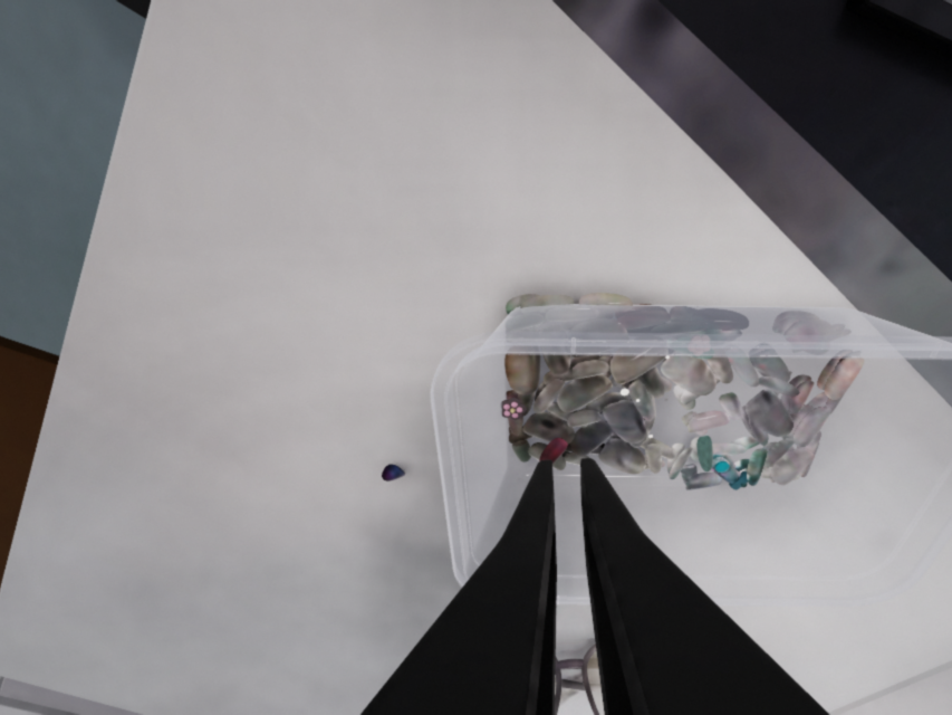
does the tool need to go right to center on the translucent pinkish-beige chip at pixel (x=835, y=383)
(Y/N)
Y
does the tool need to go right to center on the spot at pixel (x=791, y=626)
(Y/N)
Y
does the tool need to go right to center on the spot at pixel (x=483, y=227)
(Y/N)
N
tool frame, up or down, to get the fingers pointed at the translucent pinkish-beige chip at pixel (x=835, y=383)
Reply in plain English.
It's down.
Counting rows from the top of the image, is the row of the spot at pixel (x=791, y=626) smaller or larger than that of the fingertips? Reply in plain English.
The row number is larger for the spot at pixel (x=791, y=626).
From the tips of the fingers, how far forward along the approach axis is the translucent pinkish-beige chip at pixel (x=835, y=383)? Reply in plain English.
Around 59 mm to go.
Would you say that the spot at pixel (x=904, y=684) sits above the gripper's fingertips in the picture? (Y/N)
N.
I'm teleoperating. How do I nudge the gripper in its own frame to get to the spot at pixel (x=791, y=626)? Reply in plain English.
Go 147 mm to the right, 195 mm down and 67 mm forward.
